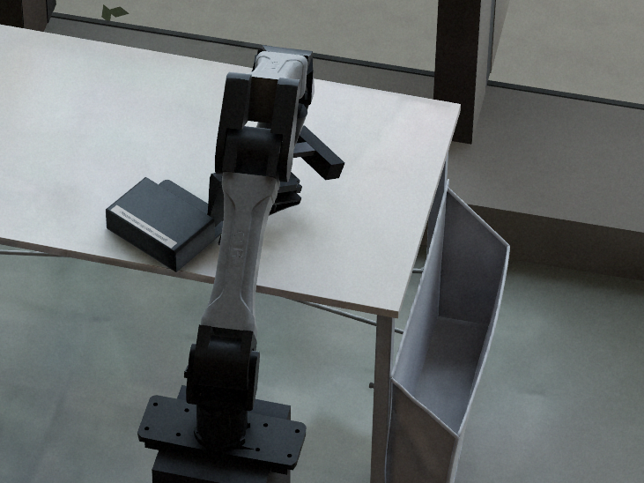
* **d(the surface at (449,248), the black holder at (163,237)):** 0.6 m.
* **the surface at (243,360) vs the surface at (449,248) farther:** The surface at (449,248).
* **Distance (the surface at (617,294), the surface at (243,360)):** 1.5 m.
* **the black holder at (163,237) or the surface at (617,294) in front:** The black holder at (163,237).
* **more remote of the surface at (461,124) and the surface at (389,292):** The surface at (461,124).
